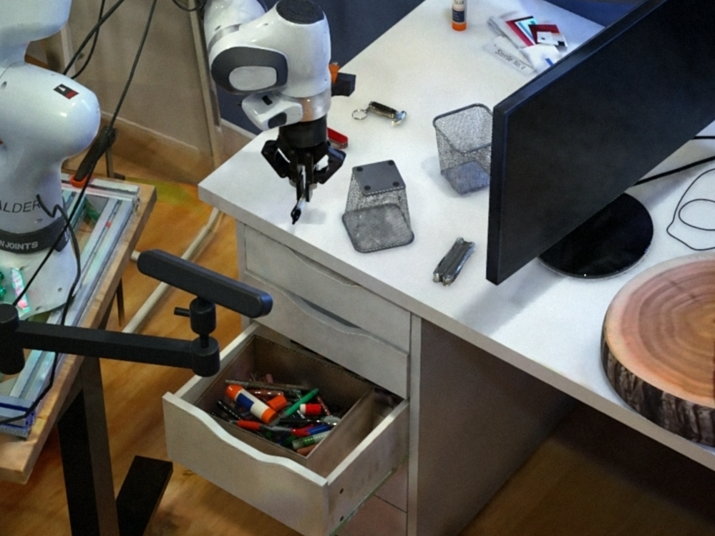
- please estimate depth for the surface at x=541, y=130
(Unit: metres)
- 2.99 m
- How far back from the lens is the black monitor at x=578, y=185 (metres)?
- 3.15 m
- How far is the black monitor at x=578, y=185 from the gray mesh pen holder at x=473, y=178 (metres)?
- 0.32 m
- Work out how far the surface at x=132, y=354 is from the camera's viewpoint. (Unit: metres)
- 2.63 m
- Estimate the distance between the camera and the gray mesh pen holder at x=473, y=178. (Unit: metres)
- 3.45 m
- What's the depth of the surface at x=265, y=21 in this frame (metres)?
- 3.10 m
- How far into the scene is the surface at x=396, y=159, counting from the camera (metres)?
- 3.48 m
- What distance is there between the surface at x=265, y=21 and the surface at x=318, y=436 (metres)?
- 0.73 m
